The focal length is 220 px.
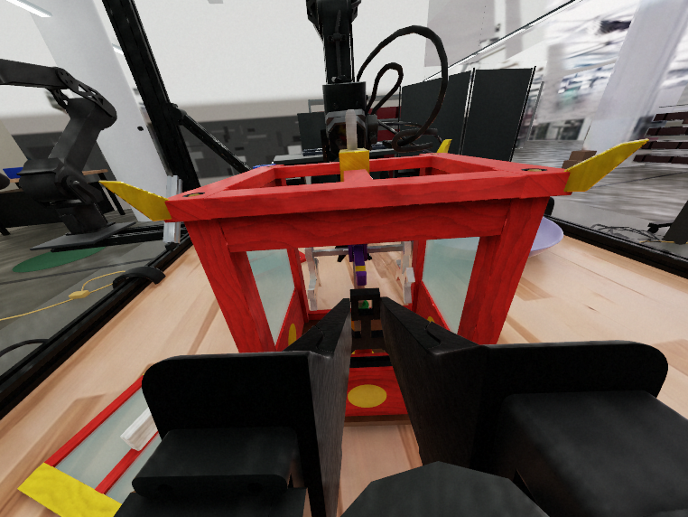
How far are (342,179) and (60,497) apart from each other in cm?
25.3

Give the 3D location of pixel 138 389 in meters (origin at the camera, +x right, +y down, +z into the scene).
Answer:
(-0.179, 0.113, 0.193)

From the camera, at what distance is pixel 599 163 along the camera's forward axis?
0.229 feet

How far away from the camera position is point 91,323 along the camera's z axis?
0.259m

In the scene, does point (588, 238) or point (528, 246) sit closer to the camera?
point (528, 246)

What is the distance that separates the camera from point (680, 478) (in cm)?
2.6

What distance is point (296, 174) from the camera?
165 mm

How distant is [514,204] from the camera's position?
8.4cm

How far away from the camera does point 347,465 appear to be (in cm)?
14.3

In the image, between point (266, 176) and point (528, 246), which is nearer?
point (528, 246)

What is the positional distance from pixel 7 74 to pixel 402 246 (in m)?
0.766

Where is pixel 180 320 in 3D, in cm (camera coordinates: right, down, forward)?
(-20.4, 7.6, 27.5)

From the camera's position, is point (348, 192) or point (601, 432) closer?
point (601, 432)

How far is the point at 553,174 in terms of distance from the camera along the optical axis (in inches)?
2.97

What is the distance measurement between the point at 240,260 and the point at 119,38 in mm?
568

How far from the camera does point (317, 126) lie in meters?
1.346

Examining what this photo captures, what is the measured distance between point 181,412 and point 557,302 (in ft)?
1.159
